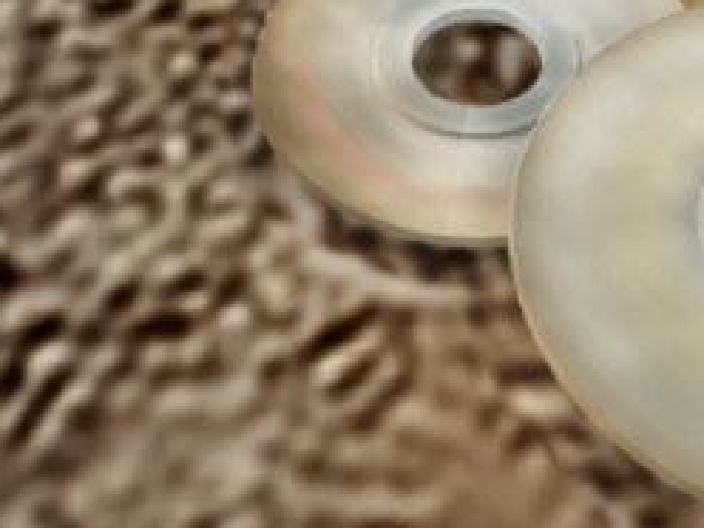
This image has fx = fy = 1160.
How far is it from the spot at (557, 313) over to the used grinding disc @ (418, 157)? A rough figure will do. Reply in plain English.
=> The spot at (557, 313) and the used grinding disc @ (418, 157) sit about 3 cm from each other.
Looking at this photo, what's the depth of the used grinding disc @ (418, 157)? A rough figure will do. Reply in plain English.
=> Relative to the camera, the used grinding disc @ (418, 157) sits at a depth of 13 cm.
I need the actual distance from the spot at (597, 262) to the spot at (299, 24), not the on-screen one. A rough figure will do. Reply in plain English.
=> The vector from the spot at (597, 262) to the spot at (299, 24) has a length of 5 cm.
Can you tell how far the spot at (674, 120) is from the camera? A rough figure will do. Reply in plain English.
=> The estimated depth of the spot at (674, 120) from the camera is 13 cm.
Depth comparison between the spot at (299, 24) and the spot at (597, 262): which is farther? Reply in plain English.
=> Comparing the spot at (299, 24) with the spot at (597, 262), the object at greater depth is the spot at (299, 24).
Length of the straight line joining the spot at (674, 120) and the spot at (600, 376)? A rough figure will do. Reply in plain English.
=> Going straight from the spot at (674, 120) to the spot at (600, 376) covers 3 cm.
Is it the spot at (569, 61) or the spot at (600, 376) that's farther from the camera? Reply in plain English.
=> Ranking the spot at (569, 61) and the spot at (600, 376) by depth, the farther comes out as the spot at (569, 61).
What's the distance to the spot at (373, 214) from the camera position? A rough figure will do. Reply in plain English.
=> The distance between the lens and the spot at (373, 214) is 13 cm.
